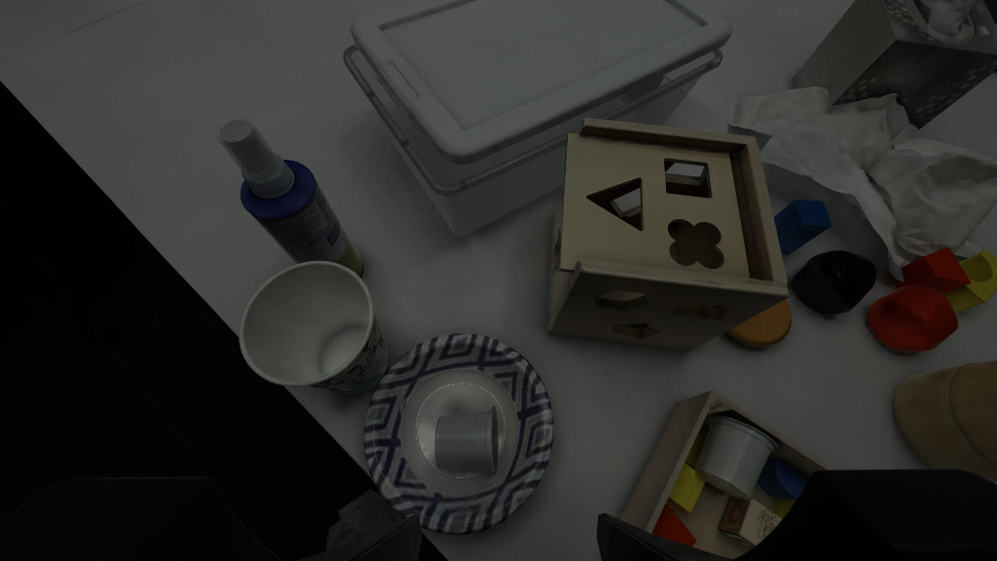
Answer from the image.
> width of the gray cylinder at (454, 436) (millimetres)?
~51 millimetres
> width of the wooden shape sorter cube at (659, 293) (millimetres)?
~181 millimetres
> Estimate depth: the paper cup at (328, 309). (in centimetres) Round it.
~34 centimetres
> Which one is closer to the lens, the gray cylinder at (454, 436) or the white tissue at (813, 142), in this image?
The gray cylinder
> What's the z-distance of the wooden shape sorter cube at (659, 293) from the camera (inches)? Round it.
~11 inches
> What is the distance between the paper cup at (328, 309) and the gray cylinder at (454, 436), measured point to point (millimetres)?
~151 millimetres
